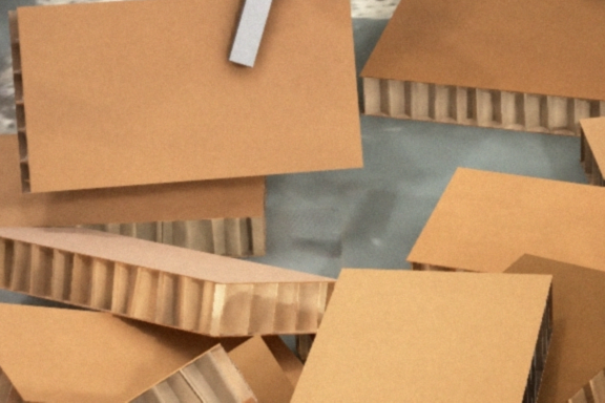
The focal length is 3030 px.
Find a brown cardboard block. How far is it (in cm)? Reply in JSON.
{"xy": [94, 127], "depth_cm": 158.1}
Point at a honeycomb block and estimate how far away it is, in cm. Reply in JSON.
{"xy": [209, 300], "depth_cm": 144.7}
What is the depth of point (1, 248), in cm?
153.9
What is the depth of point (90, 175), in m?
1.579
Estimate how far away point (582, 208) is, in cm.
155.9
